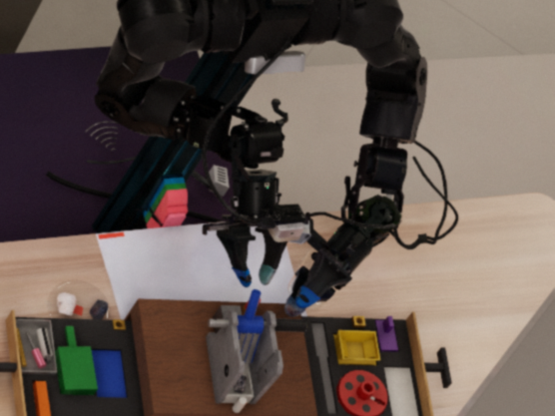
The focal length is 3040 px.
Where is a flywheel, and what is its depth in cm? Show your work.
Pixel: (363, 394)
Edge pixels: (342, 378), (382, 411)
Size in the image = √((382 − 342)² + (411 − 378)²) = 52 px
Physical size ≈ 7.6 cm
Depth = focal length × physical size ÷ size in the image = 3040 × 7.6 ÷ 52 = 444.3 cm
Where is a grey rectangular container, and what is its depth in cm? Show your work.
Pixel: (50, 367)
Edge pixels: (23, 348), (53, 344)
Size in the image = √((53 − 23)² + (348 − 344)²) = 30 px
Physical size ≈ 4.4 cm
Depth = focal length × physical size ÷ size in the image = 3040 × 4.4 ÷ 30 = 445.9 cm
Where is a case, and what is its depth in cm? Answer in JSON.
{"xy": [166, 347], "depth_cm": 434.7}
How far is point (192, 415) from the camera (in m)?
4.315
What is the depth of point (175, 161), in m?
4.494
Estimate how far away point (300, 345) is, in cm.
442.2
